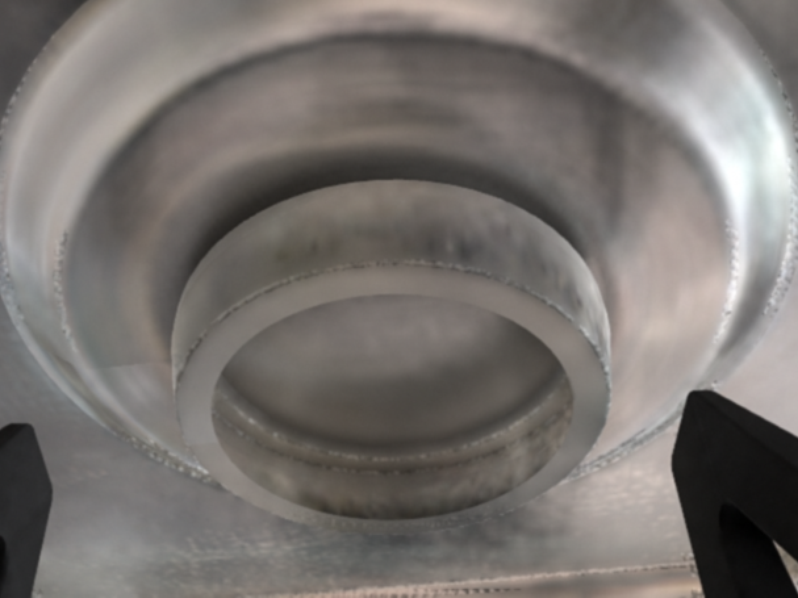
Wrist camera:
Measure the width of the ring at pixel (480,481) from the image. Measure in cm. 5.8cm
